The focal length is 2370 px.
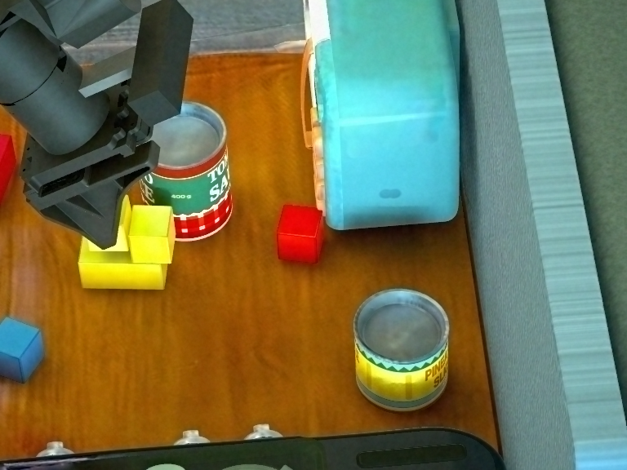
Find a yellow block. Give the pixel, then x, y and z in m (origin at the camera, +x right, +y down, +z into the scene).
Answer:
(159,233), at (-0.109, -0.001, 1.685)

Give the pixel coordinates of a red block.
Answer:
[292,226]

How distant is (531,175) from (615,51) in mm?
128

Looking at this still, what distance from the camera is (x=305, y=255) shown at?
1.733m

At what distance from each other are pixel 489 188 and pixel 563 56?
171 mm

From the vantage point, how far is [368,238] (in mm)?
1753

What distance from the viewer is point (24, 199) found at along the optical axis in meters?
1.793

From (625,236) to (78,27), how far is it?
0.403 meters

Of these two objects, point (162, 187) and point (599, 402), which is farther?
point (162, 187)

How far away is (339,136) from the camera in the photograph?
65.20 inches

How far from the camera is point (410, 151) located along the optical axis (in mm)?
1670

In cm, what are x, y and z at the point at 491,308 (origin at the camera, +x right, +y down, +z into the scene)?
(12.4, 5.1, 164.8)

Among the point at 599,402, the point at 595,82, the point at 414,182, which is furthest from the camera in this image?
the point at 414,182

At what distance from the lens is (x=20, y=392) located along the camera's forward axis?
1668 mm

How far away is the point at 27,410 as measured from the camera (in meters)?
1.657

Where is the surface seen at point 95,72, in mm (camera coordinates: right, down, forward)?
(-145, -109, 1584)

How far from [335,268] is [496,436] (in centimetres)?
19.1

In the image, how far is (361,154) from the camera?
5.470 ft

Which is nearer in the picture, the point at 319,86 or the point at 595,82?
the point at 595,82
